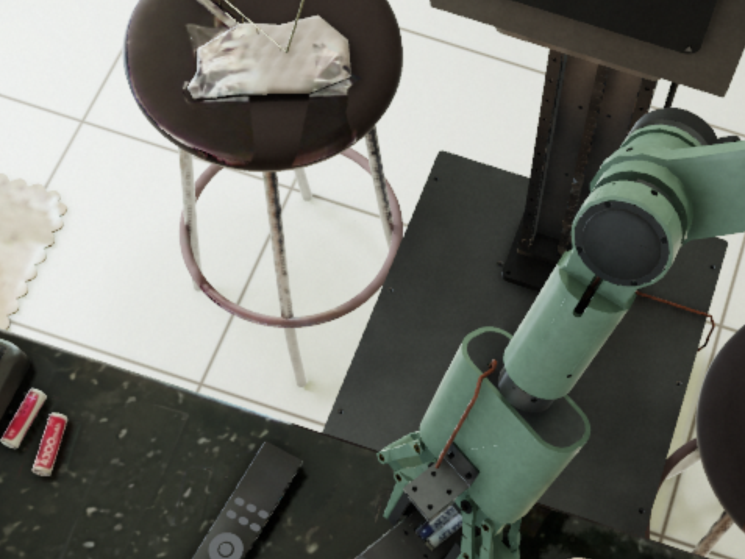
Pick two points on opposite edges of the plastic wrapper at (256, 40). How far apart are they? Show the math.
Actual span ~ 21.6 cm
Opposite edges: (193, 42), (347, 39)
Span in the image = sqrt((347 - 193)**2 + (42 - 39)**2) = 154 px
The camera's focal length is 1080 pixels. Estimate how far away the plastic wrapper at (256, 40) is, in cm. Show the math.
Distance = focal length * actual span / span in the image = 1080 * 21.6 / 154 = 151.5 cm
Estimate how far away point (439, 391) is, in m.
0.700
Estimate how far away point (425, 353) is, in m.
1.750
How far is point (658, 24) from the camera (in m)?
0.873
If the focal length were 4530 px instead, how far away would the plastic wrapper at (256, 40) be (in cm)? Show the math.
Distance = focal length * actual span / span in the image = 4530 * 21.6 / 154 = 635.4 cm
